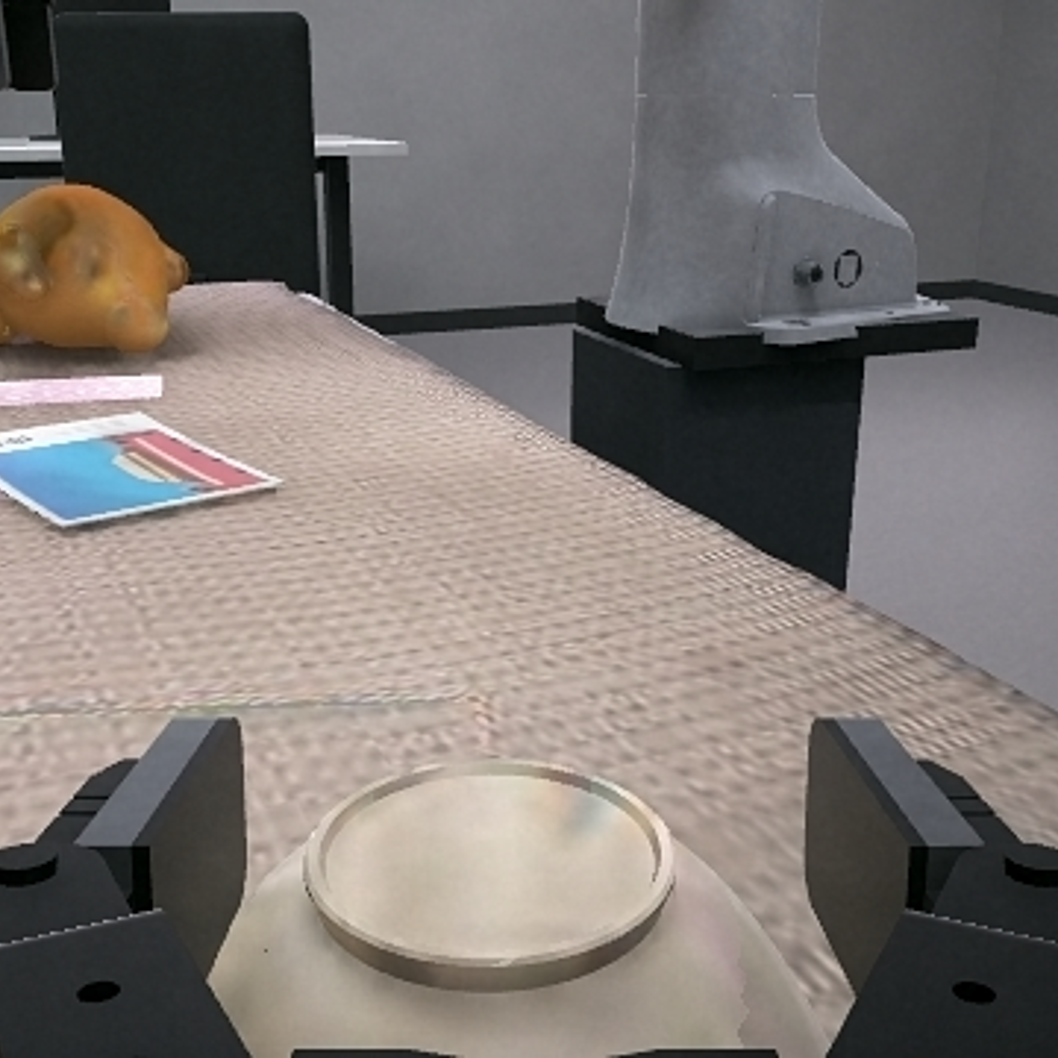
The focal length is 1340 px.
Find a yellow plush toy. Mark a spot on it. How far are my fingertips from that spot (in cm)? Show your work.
Where the fingertips would meet: at (525, 801), depth ≈ 15.2 cm
Yellow plush toy: at (66, 280), depth ≈ 77.8 cm
Forward = object depth - fingertip depth = 77.8 - 15.2 = 62.6 cm
Right of the fingertips ≈ -26.2 cm
Down from the fingertips ≈ -17.5 cm
Total distance = √(forward² + right² + down²) = √(62.6² + (-26.2)² + (-17.5)²) = 70.1 cm
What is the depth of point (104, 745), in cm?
33.1
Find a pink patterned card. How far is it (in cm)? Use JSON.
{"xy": [16, 398], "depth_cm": 69.4}
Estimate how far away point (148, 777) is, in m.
0.129
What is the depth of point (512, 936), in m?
0.158
